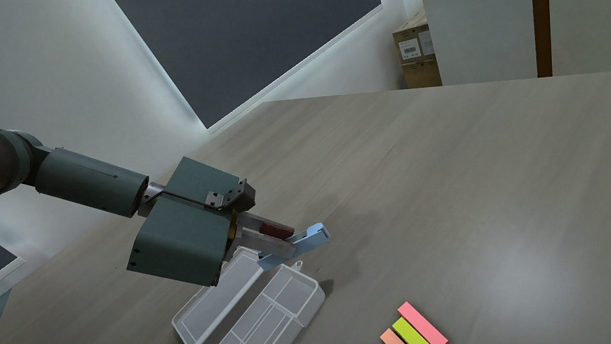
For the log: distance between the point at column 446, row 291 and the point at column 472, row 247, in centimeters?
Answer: 5.9 cm
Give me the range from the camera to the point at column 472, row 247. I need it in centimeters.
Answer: 31.9 cm
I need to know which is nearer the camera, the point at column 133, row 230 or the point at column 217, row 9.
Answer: The point at column 133, row 230
